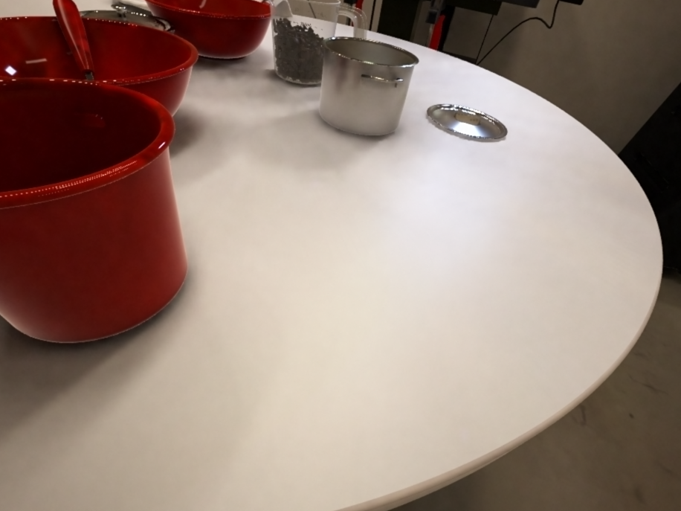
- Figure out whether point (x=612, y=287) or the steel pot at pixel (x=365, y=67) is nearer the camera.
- Point (x=612, y=287)
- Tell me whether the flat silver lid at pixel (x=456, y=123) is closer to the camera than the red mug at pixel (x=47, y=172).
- Nope
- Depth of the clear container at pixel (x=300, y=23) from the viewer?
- 362 mm
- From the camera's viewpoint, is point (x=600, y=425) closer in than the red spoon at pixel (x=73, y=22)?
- Nope
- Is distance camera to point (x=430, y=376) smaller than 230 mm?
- Yep
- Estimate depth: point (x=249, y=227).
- 209 mm
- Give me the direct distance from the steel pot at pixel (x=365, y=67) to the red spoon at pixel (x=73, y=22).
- 245 mm
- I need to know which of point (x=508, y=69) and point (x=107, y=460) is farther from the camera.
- Point (x=508, y=69)
